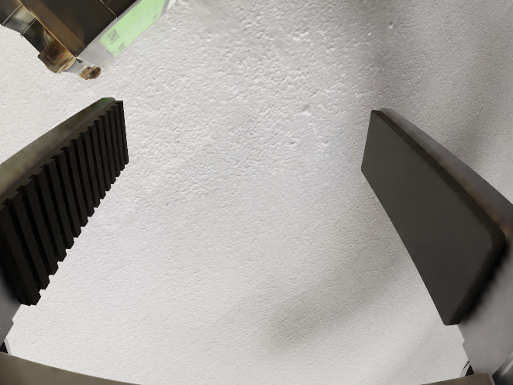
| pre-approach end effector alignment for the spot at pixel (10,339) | left: 279 mm and down: 309 mm |
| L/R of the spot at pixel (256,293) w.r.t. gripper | right |
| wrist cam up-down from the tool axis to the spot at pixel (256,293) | down: 284 mm |
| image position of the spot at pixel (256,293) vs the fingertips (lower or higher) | lower |
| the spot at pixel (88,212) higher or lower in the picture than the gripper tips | lower |
